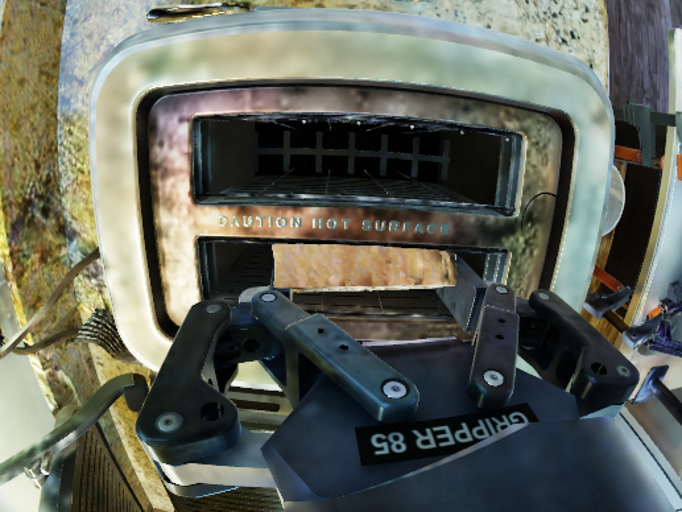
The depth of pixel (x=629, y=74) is 105.6 centimetres.
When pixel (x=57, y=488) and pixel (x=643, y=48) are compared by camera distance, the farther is pixel (x=643, y=48).
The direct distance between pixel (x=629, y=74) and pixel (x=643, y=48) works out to 20.5 centimetres.
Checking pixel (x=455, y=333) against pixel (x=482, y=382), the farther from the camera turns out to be pixel (x=455, y=333).
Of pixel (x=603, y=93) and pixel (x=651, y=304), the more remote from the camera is pixel (x=651, y=304).
